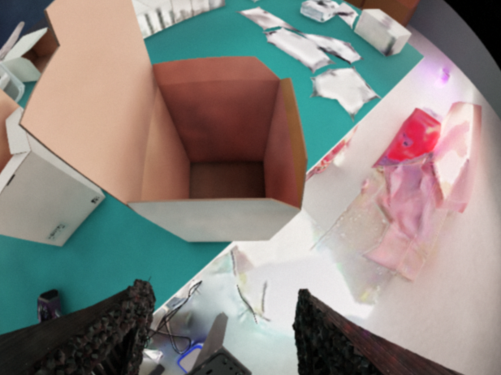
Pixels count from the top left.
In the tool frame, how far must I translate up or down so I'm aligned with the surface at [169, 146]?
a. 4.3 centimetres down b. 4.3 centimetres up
b. 4.3 centimetres up

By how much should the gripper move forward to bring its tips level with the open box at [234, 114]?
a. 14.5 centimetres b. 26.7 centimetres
b. 26.7 centimetres

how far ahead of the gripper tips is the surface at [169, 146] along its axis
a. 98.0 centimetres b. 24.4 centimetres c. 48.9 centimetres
b. 24.4 centimetres

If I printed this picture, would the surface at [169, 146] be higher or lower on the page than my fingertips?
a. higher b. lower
a. higher

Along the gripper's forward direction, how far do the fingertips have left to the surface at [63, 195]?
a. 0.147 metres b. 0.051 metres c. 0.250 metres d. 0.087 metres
c. 0.250 metres

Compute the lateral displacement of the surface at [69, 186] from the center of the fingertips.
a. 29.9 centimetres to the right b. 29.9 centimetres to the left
b. 29.9 centimetres to the left

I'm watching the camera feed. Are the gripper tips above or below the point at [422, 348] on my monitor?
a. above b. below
a. above

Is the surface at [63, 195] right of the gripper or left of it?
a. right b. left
b. left

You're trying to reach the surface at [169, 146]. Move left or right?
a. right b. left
b. left

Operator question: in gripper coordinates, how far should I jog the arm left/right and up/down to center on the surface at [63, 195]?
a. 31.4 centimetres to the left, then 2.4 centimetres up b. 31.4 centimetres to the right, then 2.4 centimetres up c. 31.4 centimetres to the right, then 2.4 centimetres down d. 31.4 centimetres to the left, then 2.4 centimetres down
d. 31.4 centimetres to the left, then 2.4 centimetres down

